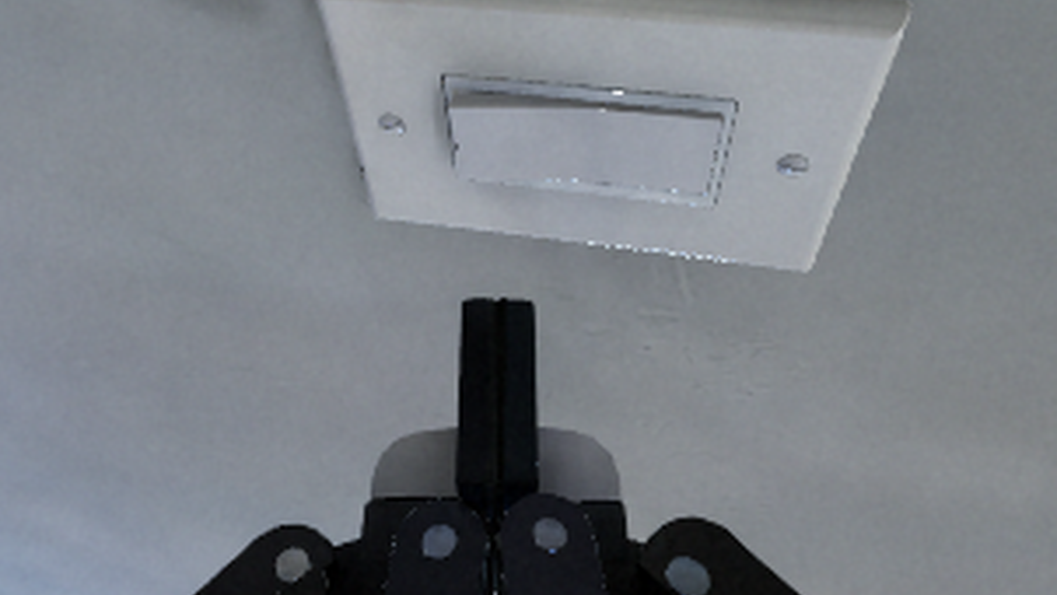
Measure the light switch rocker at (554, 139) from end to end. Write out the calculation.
Real span: about 6.1 cm
Endpoints: (452, 133), (714, 150)
Span in pixels = sqrt((714 - 452)^2 + (150 - 133)^2) = 263 px
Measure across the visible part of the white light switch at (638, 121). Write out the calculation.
Real span: about 12.0 cm
Endpoints: (347, 104), (864, 135)
Span in pixels = sqrt((864 - 347)^2 + (135 - 104)^2) = 518 px
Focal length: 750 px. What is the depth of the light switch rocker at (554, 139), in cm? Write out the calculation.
Depth = focal length * real span / span in pixels = 750 * 6.1 / 263 = 17.4 cm
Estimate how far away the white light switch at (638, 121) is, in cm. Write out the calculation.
Depth = focal length * real span / span in pixels = 750 * 12.0 / 518 = 17.4 cm
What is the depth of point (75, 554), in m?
0.629
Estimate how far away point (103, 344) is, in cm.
33.4
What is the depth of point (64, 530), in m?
0.579
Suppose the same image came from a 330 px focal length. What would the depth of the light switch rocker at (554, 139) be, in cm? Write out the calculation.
Depth = focal length * real span / span in pixels = 330 * 6.1 / 263 = 7.7 cm
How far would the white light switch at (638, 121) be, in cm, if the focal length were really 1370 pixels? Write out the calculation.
Depth = focal length * real span / span in pixels = 1370 * 12.0 / 518 = 31.7 cm
